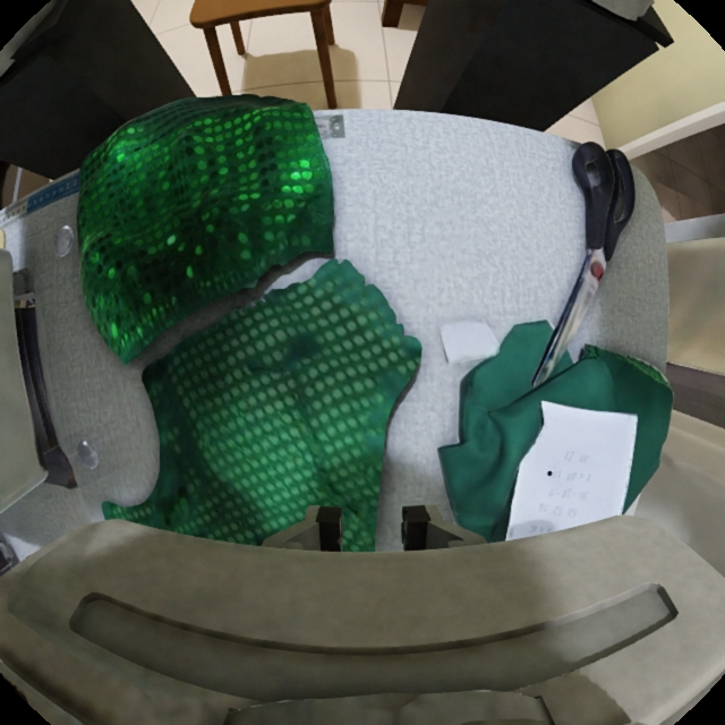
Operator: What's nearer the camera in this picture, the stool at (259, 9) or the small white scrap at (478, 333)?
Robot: small white scrap
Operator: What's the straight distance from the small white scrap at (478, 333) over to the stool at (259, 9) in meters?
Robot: 0.807
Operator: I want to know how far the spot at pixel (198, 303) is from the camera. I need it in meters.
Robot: 0.181
